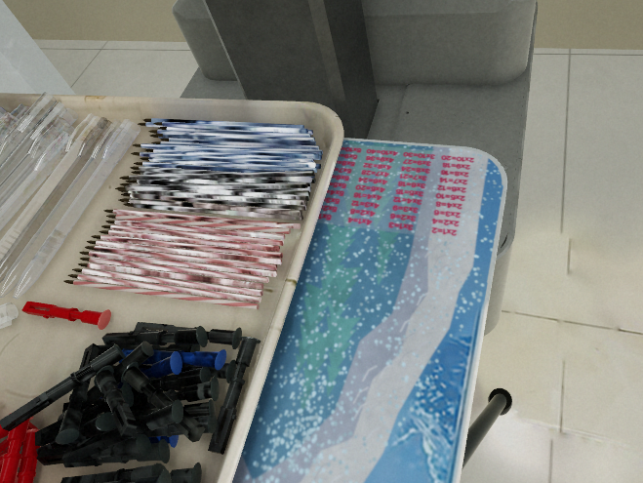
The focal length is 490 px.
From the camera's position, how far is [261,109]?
1.055 ft

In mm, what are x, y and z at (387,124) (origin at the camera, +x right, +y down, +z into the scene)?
(86, -151, 634)

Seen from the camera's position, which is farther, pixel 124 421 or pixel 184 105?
pixel 184 105

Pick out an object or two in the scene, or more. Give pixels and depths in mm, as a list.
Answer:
- red striped ink refill (232,282): 259 mm
- black push button (209,391): 215 mm

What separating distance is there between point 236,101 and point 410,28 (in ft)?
1.164

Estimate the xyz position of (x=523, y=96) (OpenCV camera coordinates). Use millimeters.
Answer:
(251, -180, 605)

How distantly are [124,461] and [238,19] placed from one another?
1.314ft

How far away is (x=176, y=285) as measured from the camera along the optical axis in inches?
10.66

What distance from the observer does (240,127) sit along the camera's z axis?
32.4 cm

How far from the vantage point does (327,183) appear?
0.270 meters

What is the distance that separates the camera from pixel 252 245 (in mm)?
270

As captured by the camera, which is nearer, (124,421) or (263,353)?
(124,421)

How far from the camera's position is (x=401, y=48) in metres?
0.622

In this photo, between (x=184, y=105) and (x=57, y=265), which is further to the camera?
(x=184, y=105)

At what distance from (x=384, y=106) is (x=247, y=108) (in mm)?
366

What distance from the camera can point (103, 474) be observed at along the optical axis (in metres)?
0.208

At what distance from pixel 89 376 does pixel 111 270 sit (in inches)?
2.91

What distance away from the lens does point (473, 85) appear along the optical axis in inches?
25.03
